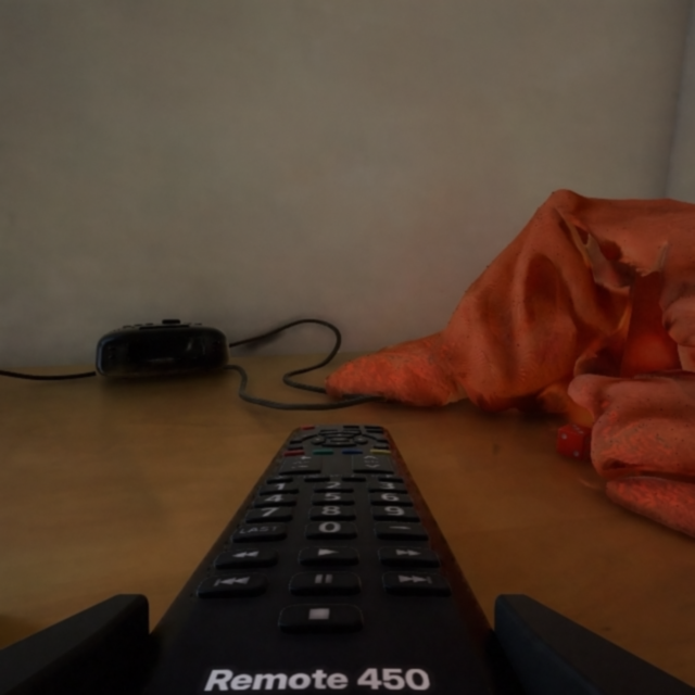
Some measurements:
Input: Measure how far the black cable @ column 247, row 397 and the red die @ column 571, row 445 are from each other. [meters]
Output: That's roughly 0.203 m.
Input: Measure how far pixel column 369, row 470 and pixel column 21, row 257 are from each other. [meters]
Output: That's roughly 0.454 m.
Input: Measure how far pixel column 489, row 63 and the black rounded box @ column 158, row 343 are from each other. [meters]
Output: That's roughly 0.445 m.
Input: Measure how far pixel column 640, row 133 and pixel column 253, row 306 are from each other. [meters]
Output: That's roughly 0.497 m.
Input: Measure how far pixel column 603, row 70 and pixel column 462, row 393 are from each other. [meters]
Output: That's roughly 0.447 m.
